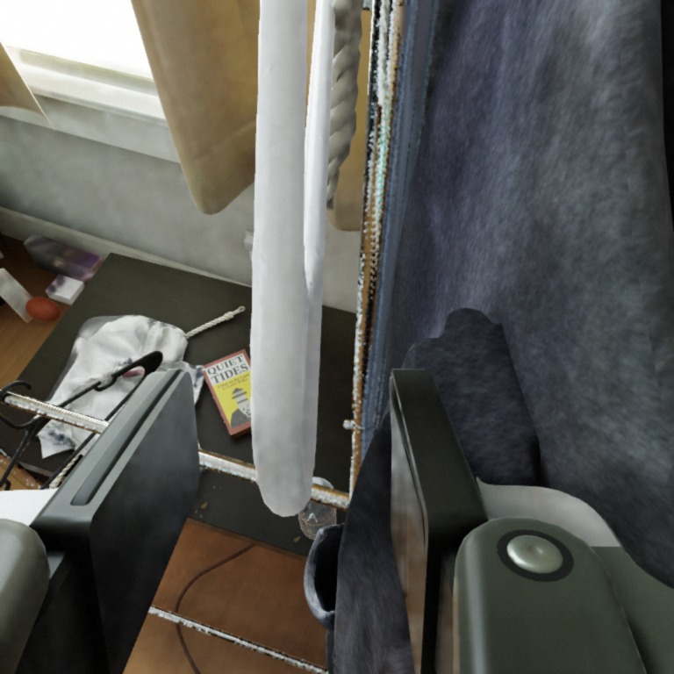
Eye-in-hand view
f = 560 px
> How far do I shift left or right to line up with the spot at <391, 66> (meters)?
Right: 0.028 m.
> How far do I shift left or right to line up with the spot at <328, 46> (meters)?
Right: 0.004 m.
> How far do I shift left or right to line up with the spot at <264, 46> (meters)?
Left: 0.003 m.
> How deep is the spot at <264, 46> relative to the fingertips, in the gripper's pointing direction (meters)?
0.006 m.
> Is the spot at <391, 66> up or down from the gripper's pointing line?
Up.
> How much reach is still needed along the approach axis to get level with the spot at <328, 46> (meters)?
0.120 m.
